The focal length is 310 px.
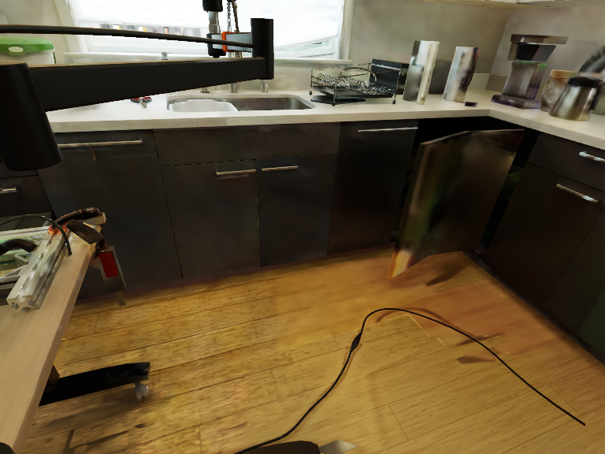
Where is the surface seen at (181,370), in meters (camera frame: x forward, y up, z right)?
(1.300, -0.598, -0.503)

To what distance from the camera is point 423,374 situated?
133.6 cm

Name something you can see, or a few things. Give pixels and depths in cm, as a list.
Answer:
- dish rack [384, 81]: 170.4 cm
- cabinet door [228, 223]: 152.5 cm

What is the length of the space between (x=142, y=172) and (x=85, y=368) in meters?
0.842

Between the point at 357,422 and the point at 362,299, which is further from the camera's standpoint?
the point at 362,299

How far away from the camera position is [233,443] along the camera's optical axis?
108.2 cm

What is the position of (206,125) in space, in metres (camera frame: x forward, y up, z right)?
(1.245, 0.403, -0.381)

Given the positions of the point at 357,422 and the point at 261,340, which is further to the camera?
the point at 261,340

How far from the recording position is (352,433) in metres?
1.126

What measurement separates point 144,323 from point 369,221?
1.288 m

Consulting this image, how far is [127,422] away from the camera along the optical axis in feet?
3.681

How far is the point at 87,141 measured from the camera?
3.785 feet

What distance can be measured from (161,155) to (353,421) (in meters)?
1.268

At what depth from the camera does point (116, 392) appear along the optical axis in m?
1.213

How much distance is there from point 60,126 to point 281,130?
80.7 cm

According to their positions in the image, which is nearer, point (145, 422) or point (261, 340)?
point (145, 422)

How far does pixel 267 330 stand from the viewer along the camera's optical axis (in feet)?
4.902

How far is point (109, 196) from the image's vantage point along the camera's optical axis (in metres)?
1.279
